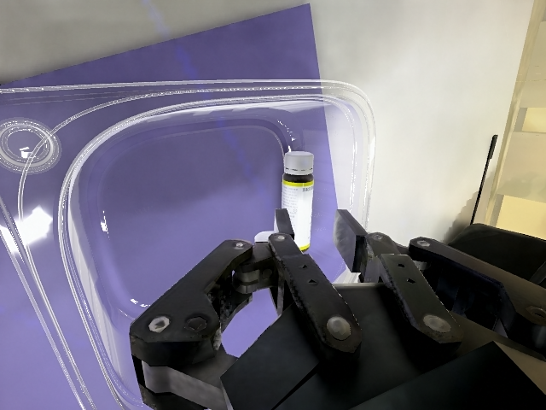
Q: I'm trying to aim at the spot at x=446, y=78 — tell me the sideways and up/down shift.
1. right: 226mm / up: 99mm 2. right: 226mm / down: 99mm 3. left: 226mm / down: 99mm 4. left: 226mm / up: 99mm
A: 1.
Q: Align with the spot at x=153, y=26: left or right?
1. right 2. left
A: 2.
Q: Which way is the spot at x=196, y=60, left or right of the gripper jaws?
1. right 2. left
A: 2.
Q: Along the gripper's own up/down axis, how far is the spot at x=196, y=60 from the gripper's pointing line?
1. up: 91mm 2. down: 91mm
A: 1.
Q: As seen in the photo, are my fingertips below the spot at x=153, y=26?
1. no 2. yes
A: 2.
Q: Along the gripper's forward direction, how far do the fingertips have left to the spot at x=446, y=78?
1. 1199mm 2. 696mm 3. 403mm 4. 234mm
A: 4.
